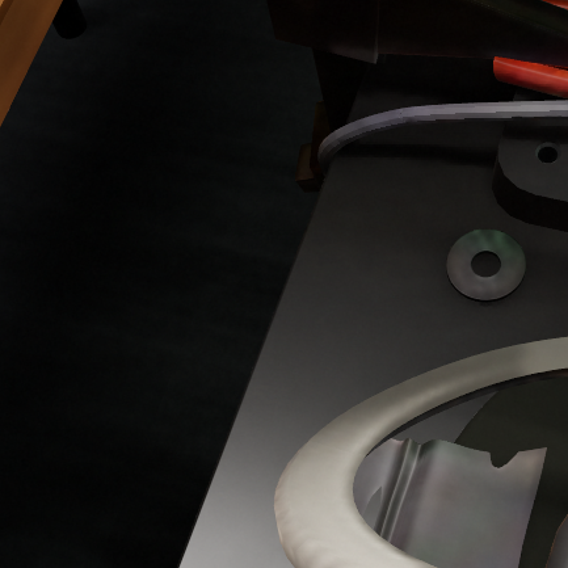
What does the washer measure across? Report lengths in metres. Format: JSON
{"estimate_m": 0.02}

